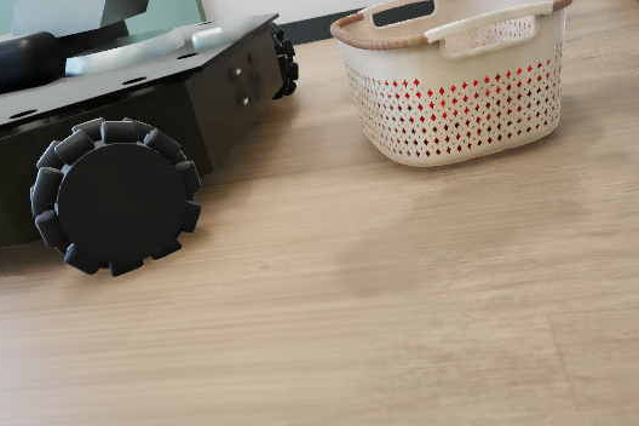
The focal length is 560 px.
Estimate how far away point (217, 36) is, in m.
0.694
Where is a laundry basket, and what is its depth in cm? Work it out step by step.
Position in the image: (381, 51)
Endpoints: (352, 94), (563, 52)
Size in the image = sqrt((563 - 352)^2 + (94 - 52)^2) = 215 px
Actual size ≈ 23.7 cm
Distance = focal length * actual size / size in the image = 560 * 23.7 / 215 = 61.7 cm
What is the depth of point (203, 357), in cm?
40.3
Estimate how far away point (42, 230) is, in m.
0.501
